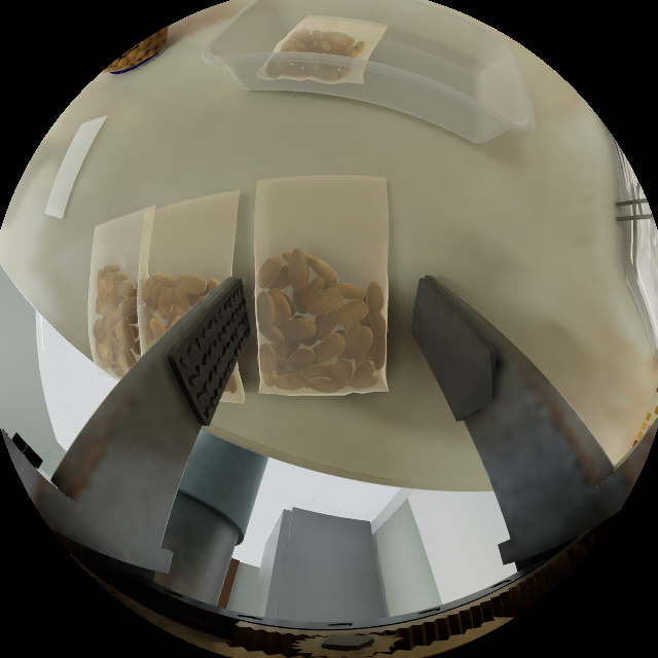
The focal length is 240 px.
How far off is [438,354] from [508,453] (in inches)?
1.56

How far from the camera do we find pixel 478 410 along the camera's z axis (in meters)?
0.048

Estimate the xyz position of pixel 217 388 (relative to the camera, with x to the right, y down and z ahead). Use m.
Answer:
(-0.033, 0.017, 0.063)

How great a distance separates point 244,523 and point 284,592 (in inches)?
40.76

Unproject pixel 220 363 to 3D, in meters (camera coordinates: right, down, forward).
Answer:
(-0.033, 0.010, 0.066)

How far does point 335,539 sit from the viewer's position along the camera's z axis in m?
1.057

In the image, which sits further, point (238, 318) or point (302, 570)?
point (302, 570)

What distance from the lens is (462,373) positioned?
0.180 feet

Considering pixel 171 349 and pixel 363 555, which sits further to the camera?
pixel 363 555

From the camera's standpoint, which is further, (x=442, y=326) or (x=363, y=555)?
(x=363, y=555)

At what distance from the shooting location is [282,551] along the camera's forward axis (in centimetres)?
87.2

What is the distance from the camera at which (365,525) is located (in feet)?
3.994

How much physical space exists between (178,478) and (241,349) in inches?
2.01

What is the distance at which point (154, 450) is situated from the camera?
3.4 cm

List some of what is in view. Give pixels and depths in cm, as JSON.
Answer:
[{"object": "clear plastic container", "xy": [427, 83], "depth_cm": 5.1}]

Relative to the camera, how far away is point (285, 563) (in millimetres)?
796

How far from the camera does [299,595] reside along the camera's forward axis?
2.023 feet
